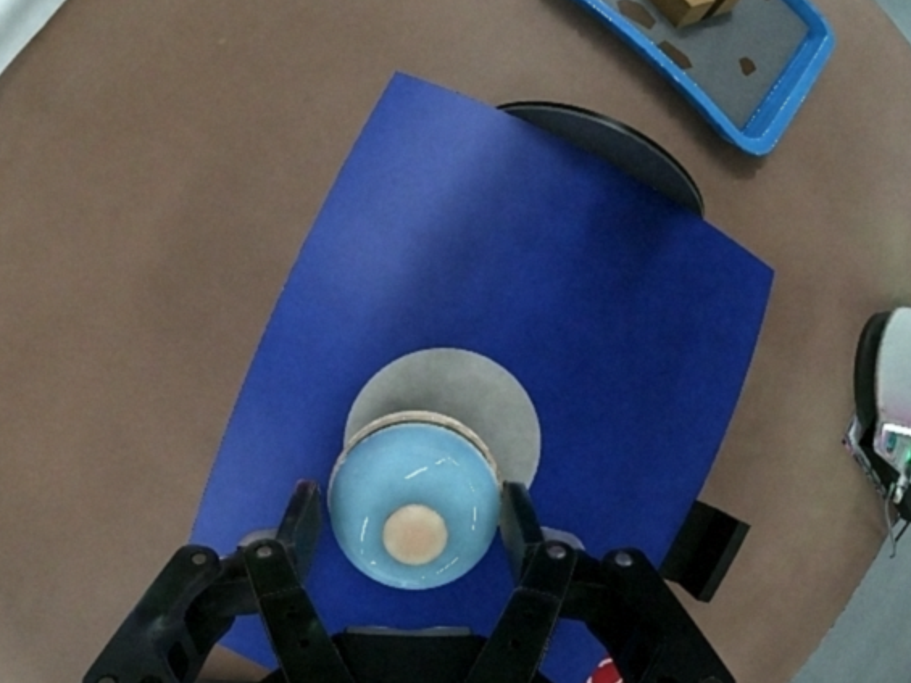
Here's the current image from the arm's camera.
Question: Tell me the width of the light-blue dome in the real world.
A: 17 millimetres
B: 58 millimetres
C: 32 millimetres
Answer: B: 58 millimetres

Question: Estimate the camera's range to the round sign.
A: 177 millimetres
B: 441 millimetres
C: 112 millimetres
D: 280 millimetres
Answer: A: 177 millimetres

